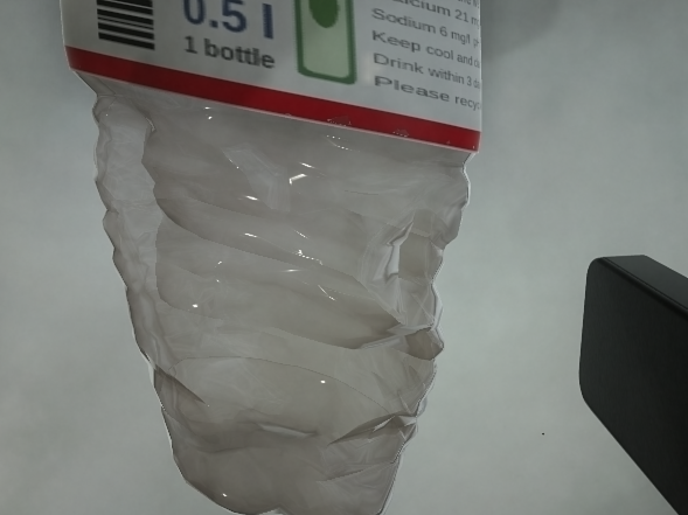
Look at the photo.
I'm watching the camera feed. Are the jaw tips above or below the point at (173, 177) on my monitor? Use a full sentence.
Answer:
The jaw tips appear below the point at (173, 177) in the frame.
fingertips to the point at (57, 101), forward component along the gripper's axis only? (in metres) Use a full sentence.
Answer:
Looking down the gripper's axis, the fingertips are behind the point at (57, 101) by 0.062 metres.
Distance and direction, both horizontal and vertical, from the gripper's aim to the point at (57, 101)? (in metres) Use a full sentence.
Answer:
Along its own axes, the gripper should go toward the point at (57, 101) by 0.059 metres to the left and 0.028 metres up.
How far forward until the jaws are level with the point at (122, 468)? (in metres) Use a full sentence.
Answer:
Along where the gripper points, the separation between its tips and the point at (122, 468) is 0.063 metres.
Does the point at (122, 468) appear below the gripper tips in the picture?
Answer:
Yes.
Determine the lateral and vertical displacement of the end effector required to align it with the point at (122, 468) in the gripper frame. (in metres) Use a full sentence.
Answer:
Getting the TCP in line with the point at (122, 468) takes 0.048 metres to the left and 0.071 metres down.
